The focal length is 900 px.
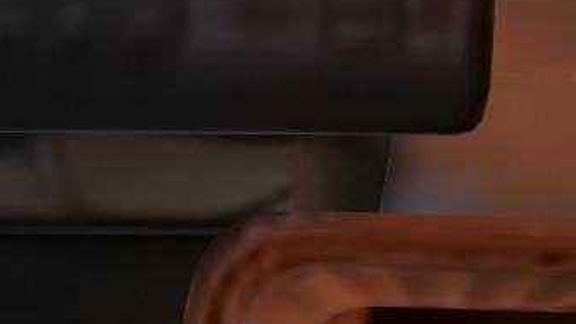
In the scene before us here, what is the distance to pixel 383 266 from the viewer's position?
0.938ft

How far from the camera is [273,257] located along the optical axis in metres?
0.273

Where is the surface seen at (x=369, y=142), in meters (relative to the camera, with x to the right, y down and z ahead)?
(0.041, -0.010, 0.448)

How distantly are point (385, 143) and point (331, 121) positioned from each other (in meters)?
0.205

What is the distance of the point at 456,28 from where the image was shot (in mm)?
239

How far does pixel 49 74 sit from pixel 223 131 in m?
0.049

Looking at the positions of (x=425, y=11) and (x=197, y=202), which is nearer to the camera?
(x=425, y=11)

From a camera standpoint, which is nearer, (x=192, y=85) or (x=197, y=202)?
(x=192, y=85)

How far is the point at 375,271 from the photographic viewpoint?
30.0cm

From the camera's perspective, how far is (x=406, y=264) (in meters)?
0.280

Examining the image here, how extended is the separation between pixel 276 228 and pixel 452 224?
0.053 meters

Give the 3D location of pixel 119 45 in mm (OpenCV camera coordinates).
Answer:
(-45, -31, 239)

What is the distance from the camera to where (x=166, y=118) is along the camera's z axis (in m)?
0.245

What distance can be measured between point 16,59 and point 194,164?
0.686 ft

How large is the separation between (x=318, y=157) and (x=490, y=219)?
0.577 feet

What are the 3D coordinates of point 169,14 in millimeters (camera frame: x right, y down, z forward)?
(-32, -39, 239)

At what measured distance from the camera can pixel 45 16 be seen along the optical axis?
240 mm

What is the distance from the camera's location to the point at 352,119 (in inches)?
9.65

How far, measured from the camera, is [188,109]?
243 mm

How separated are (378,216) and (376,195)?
16.3cm
